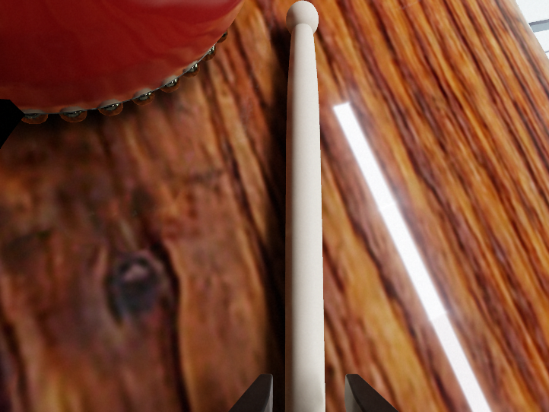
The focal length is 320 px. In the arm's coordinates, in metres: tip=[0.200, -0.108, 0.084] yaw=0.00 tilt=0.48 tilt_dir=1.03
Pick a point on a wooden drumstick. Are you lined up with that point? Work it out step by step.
Wooden drumstick: pixel (306, 184)
Where the gripper would land: (303, 384)
Gap right in the image ~ 0.002 m
Gap up in the image ~ 0.073 m
Image right, in the arm's axes = (cos(yaw), sin(yaw)) = (cos(0.00), sin(0.00)) = (1.000, 0.000)
Image up, in the arm's axes = (-sin(yaw), cos(yaw)) = (0.000, 1.000)
Move = gap right * image right + gap up * image up = 0.002 * (1.000, 0.000) + 0.073 * (0.000, 1.000) = (0.002, 0.073) m
Target = tip + move = (0.200, -0.108) + (0.002, 0.073) = (0.202, -0.035) m
Length of the move = sqrt(0.002**2 + 0.073**2) = 0.073 m
Lined up (within 0.02 m)? 0.073 >= 0.02, so no
